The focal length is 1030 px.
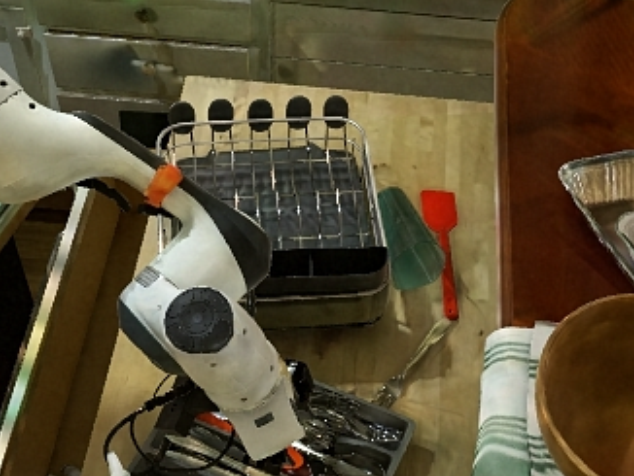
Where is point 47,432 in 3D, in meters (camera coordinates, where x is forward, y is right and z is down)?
(1.567, -0.411, 0.297)

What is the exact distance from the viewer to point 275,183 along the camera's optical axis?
1.673 metres

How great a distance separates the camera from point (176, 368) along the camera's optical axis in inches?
41.86

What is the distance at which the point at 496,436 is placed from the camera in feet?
3.915

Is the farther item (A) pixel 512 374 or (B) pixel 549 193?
(B) pixel 549 193

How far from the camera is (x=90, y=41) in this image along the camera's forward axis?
2338mm

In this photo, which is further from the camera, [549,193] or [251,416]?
[549,193]

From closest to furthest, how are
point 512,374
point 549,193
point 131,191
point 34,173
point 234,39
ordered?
point 34,173 → point 512,374 → point 549,193 → point 131,191 → point 234,39

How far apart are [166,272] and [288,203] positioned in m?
0.590

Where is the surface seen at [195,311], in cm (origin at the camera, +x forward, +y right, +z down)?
(100.2, -11.8, 7.2)

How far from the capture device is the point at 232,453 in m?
1.320

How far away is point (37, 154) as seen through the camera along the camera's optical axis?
3.378 ft

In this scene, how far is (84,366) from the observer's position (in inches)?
67.28

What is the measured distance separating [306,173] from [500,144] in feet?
1.078

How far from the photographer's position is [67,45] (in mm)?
2352

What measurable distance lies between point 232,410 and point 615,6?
1.070 metres

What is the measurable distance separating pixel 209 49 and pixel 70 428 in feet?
3.311
